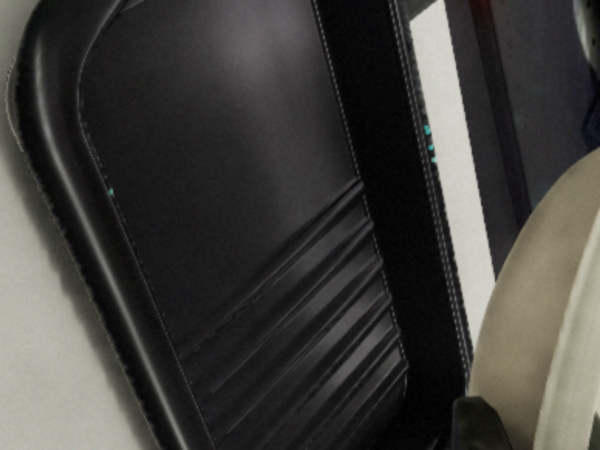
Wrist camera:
depth reading for the black ribbed baking tray at (229, 54) ... 28.9 centimetres.
depth reading for point (170, 173) ... 27.5 centimetres.
depth reading for point (206, 88) ... 28.3 centimetres.
depth reading for point (0, 59) ... 23.1 centimetres.
depth reading for point (529, 82) ... 52.2 centimetres.
